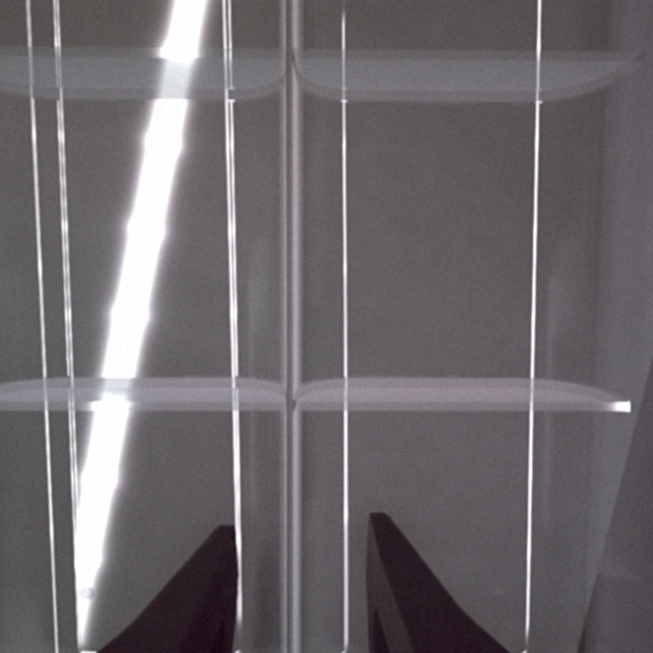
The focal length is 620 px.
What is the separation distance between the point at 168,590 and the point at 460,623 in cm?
3.8

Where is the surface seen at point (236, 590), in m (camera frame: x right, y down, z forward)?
(-0.016, 0.046, 0.109)

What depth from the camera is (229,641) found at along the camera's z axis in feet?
0.33

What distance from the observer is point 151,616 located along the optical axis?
0.246ft

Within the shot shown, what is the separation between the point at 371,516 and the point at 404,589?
25mm

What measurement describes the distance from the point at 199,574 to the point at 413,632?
0.109 feet

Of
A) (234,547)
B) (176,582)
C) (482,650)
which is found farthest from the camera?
(234,547)

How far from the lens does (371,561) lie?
100mm

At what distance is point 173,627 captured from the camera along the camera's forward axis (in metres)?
0.07

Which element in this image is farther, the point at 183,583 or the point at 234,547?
the point at 234,547

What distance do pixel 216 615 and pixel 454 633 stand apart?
0.04 metres

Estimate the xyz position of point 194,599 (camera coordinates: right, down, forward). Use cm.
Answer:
(-1.7, 3.5, 7.9)

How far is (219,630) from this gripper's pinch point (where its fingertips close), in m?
0.02

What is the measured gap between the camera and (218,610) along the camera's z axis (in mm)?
89

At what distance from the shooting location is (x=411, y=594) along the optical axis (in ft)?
0.25

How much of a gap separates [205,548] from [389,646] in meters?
0.03

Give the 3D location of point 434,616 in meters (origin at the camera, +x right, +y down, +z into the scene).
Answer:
(0.012, 0.033, 0.070)

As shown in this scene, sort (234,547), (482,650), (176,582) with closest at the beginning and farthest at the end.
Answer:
1. (482,650)
2. (176,582)
3. (234,547)

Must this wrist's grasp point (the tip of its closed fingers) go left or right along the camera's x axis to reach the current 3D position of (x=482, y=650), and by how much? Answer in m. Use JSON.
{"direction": "right", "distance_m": 0.020}

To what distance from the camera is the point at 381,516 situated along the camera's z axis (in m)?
0.10

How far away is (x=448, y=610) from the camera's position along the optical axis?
0.236 ft

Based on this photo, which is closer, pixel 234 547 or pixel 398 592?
pixel 398 592

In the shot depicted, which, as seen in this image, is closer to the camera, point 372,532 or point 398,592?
point 398,592

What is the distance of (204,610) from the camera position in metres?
0.08

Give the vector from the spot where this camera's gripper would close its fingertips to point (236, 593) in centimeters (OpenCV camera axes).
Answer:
(-1.1, 0.8, 0.0)
